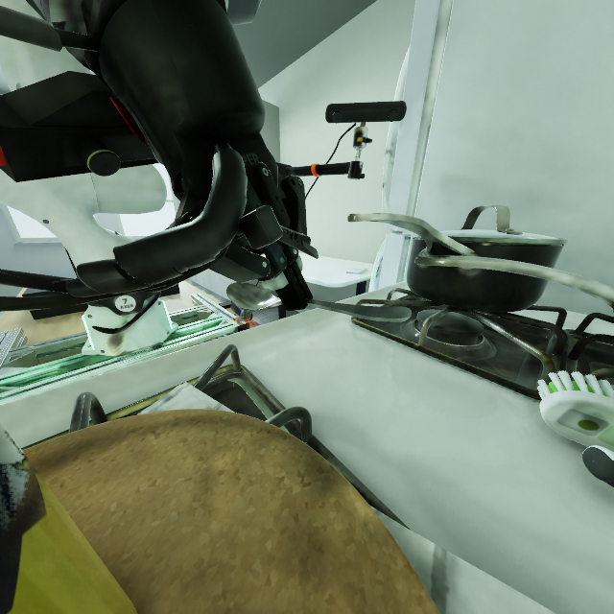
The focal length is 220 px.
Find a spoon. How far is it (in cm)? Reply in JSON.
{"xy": [371, 316], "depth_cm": 15.4}
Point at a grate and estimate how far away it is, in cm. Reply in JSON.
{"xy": [549, 367], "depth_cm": 17.9}
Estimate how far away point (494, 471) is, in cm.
12.8
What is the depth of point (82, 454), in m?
0.08
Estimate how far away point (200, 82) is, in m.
0.10
